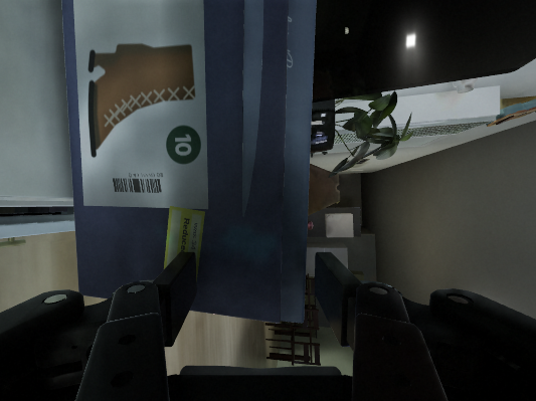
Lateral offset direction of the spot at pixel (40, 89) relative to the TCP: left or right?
left
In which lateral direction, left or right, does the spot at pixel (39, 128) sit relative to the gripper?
left
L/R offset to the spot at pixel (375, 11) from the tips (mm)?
right by 178
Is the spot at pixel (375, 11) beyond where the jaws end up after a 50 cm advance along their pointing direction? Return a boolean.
false
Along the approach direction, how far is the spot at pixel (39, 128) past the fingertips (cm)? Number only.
1.3
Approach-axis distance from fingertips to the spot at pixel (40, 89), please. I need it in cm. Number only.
1.7
